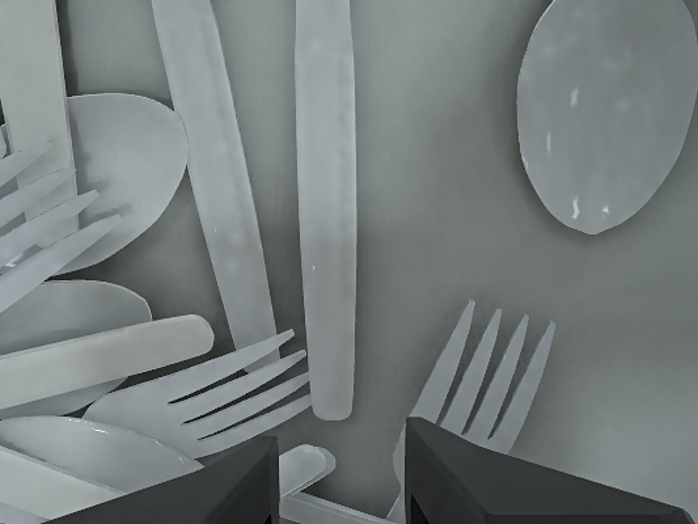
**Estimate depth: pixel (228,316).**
It's about 22 cm away.

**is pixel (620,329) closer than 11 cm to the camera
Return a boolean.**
False

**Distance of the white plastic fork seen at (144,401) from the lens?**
About 22 cm from the camera.

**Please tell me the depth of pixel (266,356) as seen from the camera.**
The depth is 22 cm.

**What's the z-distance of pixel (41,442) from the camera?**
It's 23 cm away.

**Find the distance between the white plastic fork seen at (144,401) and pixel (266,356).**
Around 3 cm.

